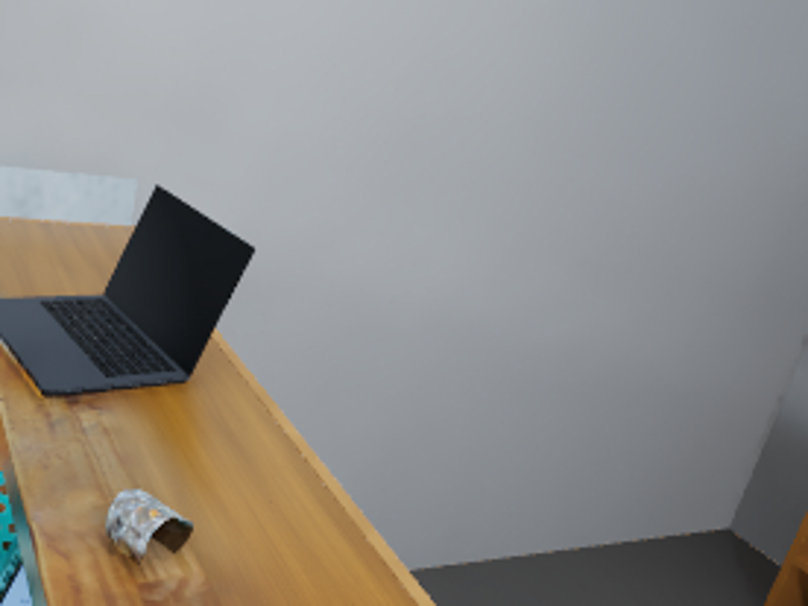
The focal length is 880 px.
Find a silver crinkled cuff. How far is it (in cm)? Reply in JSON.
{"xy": [130, 519], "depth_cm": 87.9}
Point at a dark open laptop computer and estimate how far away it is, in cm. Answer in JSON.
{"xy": [185, 282], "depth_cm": 134.0}
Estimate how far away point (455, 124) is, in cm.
233.7
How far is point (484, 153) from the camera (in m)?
2.415
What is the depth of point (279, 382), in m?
2.431
